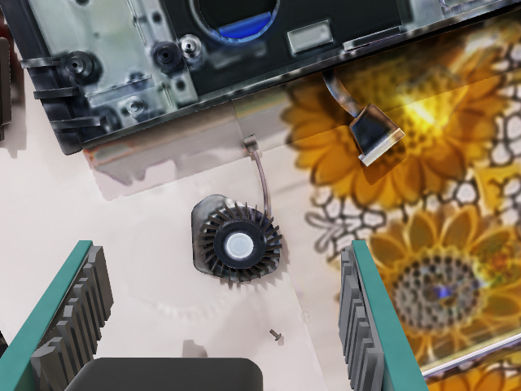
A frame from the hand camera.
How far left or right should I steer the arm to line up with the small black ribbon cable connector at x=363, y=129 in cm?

4.9 centimetres right

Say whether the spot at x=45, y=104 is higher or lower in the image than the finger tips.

higher

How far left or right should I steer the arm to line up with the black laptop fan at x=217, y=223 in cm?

0.5 centimetres left

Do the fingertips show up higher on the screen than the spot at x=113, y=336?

yes

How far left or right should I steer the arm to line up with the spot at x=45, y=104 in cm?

6.1 centimetres left

